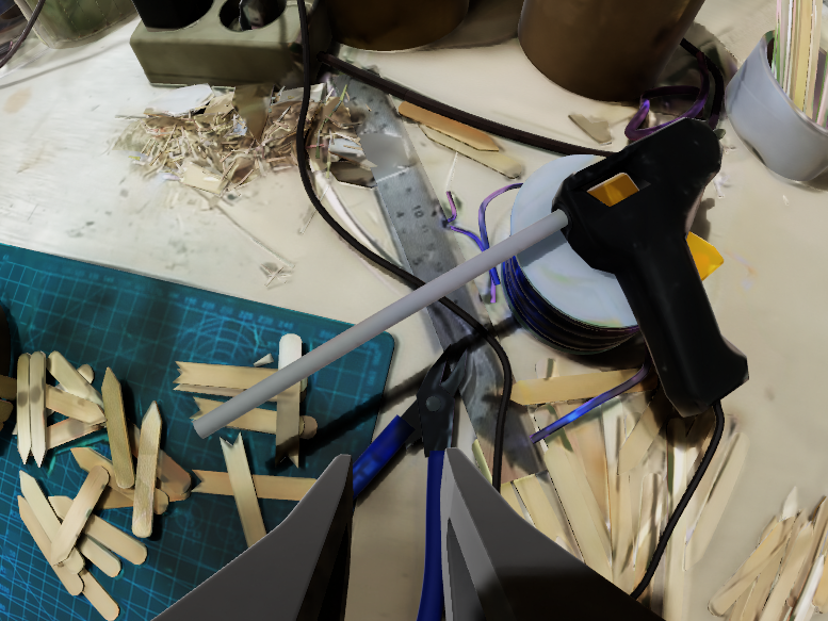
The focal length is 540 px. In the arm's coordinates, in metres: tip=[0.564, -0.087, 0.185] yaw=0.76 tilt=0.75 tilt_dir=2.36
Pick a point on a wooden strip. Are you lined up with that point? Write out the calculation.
Wooden strip: at (290, 436)
Spot straight below the gripper: (400, 474)
Error right in the picture ≈ -0.048 m
Error up in the picture ≈ 0.015 m
Picture right, in the arm's axes = (cos(yaw), sin(yaw)) = (cos(0.76), sin(0.76)) = (0.725, 0.689)
Picture up, in the arm's axes = (-sin(yaw), cos(yaw)) = (-0.689, 0.725)
Move = error right × picture right + error up × picture up = -0.048 × (0.725, 0.689) + 0.015 × (-0.689, 0.725) = (-0.045, -0.022) m
New position = tip + move = (0.564, -0.087) + (-0.045, -0.022) = (0.519, -0.109) m
Length of the move = √((-0.045)² + (-0.022)²) = 0.050 m
Lined up (within 0.02 m)? 0.050 ≥ 0.02, so no
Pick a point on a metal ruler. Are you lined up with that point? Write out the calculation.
Metal ruler: at (387, 147)
Spot straight below the gripper: (400, 474)
Error right in the picture ≈ -0.010 m
Error up in the picture ≈ 0.161 m
Picture right, in the arm's axes = (cos(yaw), sin(yaw)) = (cos(0.76), sin(0.76)) = (0.725, 0.689)
Picture up, in the arm's axes = (-sin(yaw), cos(yaw)) = (-0.689, 0.725)
Move = error right × picture right + error up × picture up = -0.010 × (0.725, 0.689) + 0.161 × (-0.689, 0.725) = (-0.118, 0.110) m
New position = tip + move = (0.564, -0.087) + (-0.118, 0.110) = (0.446, 0.023) m
Length of the move = √((-0.118)² + 0.110²) = 0.161 m
Lined up (within 0.02 m)? 0.161 ≥ 0.02, so no
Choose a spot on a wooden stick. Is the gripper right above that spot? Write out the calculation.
Wooden stick: at (126, 463)
Spot straight below the gripper: (400, 474)
Error right in the picture ≈ -0.124 m
Error up in the picture ≈ -0.003 m
Picture right, in the arm's axes = (cos(yaw), sin(yaw)) = (cos(0.76), sin(0.76)) = (0.725, 0.689)
Picture up, in the arm's axes = (-sin(yaw), cos(yaw)) = (-0.689, 0.725)
Move = error right × picture right + error up × picture up = -0.124 × (0.725, 0.689) + (-0.003) × (-0.689, 0.725) = (-0.088, -0.088) m
New position = tip + move = (0.564, -0.087) + (-0.088, -0.088) = (0.476, -0.175) m
Length of the move = √((-0.088)² + (-0.088)²) = 0.124 m
Lined up (within 0.02 m)? 0.124 ≥ 0.02, so no
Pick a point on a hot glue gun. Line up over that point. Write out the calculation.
Hot glue gun: at (654, 198)
Spot straight below the gripper: (400, 474)
Error right in the picture ≈ 0.096 m
Error up in the picture ≈ 0.100 m
Picture right, in the arm's axes = (cos(yaw), sin(yaw)) = (cos(0.76), sin(0.76)) = (0.725, 0.689)
Picture up, in the arm's axes = (-sin(yaw), cos(yaw)) = (-0.689, 0.725)
Move = error right × picture right + error up × picture up = 0.096 × (0.725, 0.689) + 0.100 × (-0.689, 0.725) = (0.001, 0.139) m
New position = tip + move = (0.564, -0.087) + (0.001, 0.139) = (0.565, 0.052) m
Length of the move = √(0.001² + 0.139²) = 0.139 m
Already lined up (within 0.02 m)? 0.139 ≥ 0.02, so no
